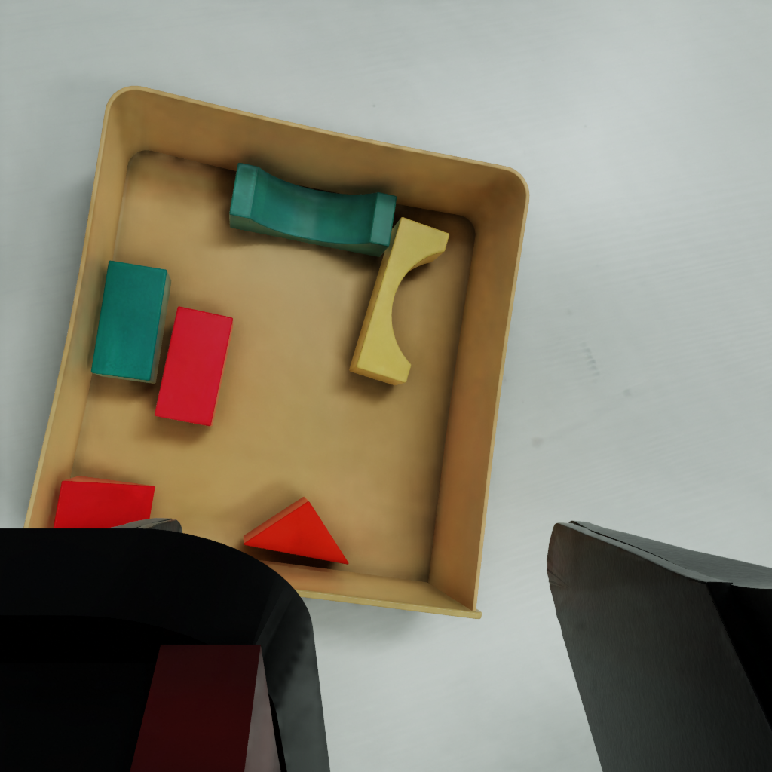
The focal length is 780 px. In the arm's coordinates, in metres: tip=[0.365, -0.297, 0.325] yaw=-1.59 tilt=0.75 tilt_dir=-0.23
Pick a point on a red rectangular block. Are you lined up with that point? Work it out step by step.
Red rectangular block: pixel (191, 351)
Spot straight below the gripper: (287, 455)
Gap right in the image ≈ -0.045 m
Gap up in the image ≈ 0.047 m
Image right, in the arm's axes = (cos(yaw), sin(yaw)) = (cos(-1.59), sin(-1.59)) = (-0.019, -1.000)
Image up, in the arm's axes = (-sin(yaw), cos(yaw)) = (1.000, -0.019)
Move = gap right × image right + gap up × image up = -0.045 × (-0.019, -1.000) + 0.047 × (1.000, -0.019) = (0.048, 0.044) m
Goal = tip + move = (0.365, -0.297) + (0.048, 0.044) = (0.413, -0.253) m
Length of the move = √(0.048² + 0.044²) = 0.065 m
Lined up (within 0.02 m)? 0.065 ≥ 0.02, so no
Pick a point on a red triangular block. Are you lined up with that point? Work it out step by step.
Red triangular block: pixel (302, 531)
Spot straight below the gripper: (287, 455)
Gap right in the image ≈ 0.005 m
Gap up in the image ≈ -0.033 m
Image right, in the arm's axes = (cos(yaw), sin(yaw)) = (cos(-1.59), sin(-1.59)) = (-0.019, -1.000)
Image up, in the arm's axes = (-sin(yaw), cos(yaw)) = (1.000, -0.019)
Move = gap right × image right + gap up × image up = 0.005 × (-0.019, -1.000) + (-0.033) × (1.000, -0.019) = (-0.033, -0.004) m
Goal = tip + move = (0.365, -0.297) + (-0.033, -0.004) = (0.332, -0.301) m
Length of the move = √((-0.033)² + (-0.004)²) = 0.033 m
Lined up (within 0.02 m)? 0.033 ≥ 0.02, so no
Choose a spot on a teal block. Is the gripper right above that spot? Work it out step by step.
Teal block: pixel (328, 216)
Spot straight below the gripper: (287, 455)
Gap right in the image ≈ 0.018 m
Gap up in the image ≈ 0.115 m
Image right, in the arm's axes = (cos(yaw), sin(yaw)) = (cos(-1.59), sin(-1.59)) = (-0.019, -1.000)
Image up, in the arm's axes = (-sin(yaw), cos(yaw)) = (1.000, -0.019)
Move = gap right × image right + gap up × image up = 0.018 × (-0.019, -1.000) + 0.115 × (1.000, -0.019) = (0.115, -0.020) m
Goal = tip + move = (0.365, -0.297) + (0.115, -0.020) = (0.480, -0.317) m
Length of the move = √(0.115² + (-0.020)²) = 0.117 m
Lined up (within 0.02 m)? 0.117 ≥ 0.02, so no
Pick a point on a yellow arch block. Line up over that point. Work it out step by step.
Yellow arch block: pixel (376, 328)
Spot straight below the gripper: (287, 455)
Gap right in the image ≈ 0.039 m
Gap up in the image ≈ 0.060 m
Image right, in the arm's axes = (cos(yaw), sin(yaw)) = (cos(-1.59), sin(-1.59)) = (-0.019, -1.000)
Image up, in the arm's axes = (-sin(yaw), cos(yaw)) = (1.000, -0.019)
Move = gap right × image right + gap up × image up = 0.039 × (-0.019, -1.000) + 0.060 × (1.000, -0.019) = (0.059, -0.040) m
Goal = tip + move = (0.365, -0.297) + (0.059, -0.040) = (0.424, -0.337) m
Length of the move = √(0.059² + (-0.040)²) = 0.071 m
Lined up to begin with (within 0.02 m)? 0.071 ≥ 0.02, so no
